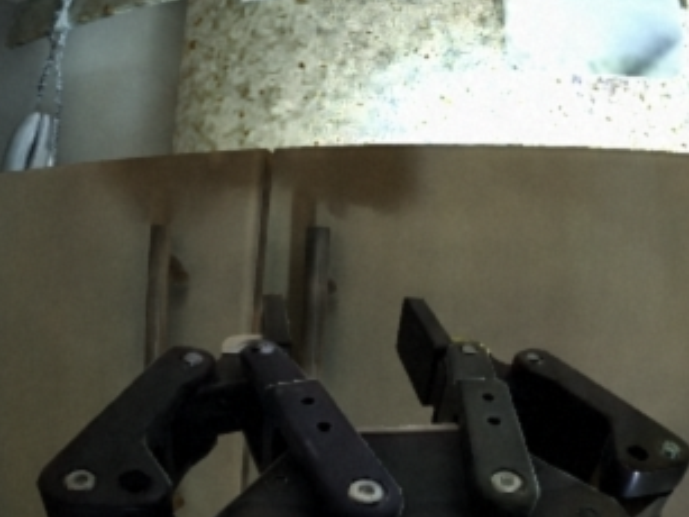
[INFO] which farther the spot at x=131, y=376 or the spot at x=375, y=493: The spot at x=131, y=376
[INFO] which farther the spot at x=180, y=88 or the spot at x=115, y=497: The spot at x=180, y=88
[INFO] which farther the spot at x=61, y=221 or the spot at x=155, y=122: The spot at x=155, y=122
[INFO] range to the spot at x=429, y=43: 22.4 inches
